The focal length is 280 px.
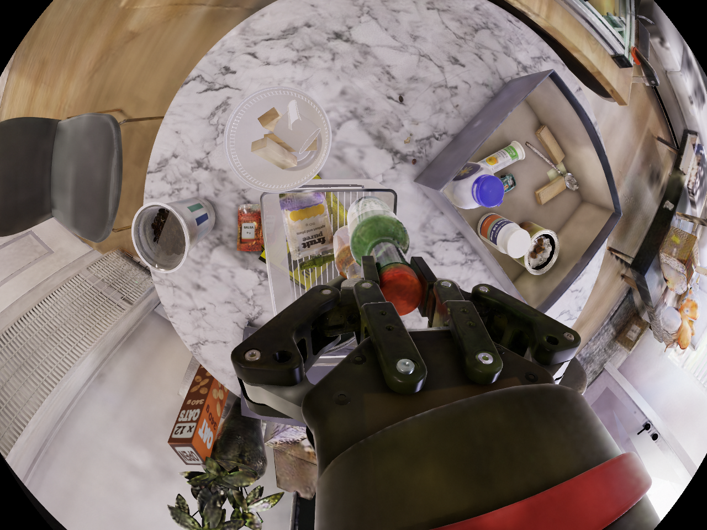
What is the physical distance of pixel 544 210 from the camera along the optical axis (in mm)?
444

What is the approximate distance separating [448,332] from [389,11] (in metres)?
0.469

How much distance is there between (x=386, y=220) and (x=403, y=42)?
336 mm

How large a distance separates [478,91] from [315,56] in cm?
26.6

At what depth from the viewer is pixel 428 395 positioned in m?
0.069

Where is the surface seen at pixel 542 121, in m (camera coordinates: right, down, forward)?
(0.342, -0.259, 0.369)

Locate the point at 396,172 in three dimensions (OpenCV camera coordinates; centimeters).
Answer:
(6.7, -14.4, 41.0)

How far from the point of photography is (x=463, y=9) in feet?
0.970

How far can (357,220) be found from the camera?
0.741ft

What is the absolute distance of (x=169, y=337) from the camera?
3.651 ft

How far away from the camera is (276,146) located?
1.077 feet

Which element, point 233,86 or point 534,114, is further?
point 534,114

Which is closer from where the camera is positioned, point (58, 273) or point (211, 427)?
point (211, 427)

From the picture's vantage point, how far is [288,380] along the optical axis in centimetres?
7.7

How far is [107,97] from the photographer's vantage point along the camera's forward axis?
2.691ft

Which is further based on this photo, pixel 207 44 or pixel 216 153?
pixel 207 44

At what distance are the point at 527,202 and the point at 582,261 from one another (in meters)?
0.154

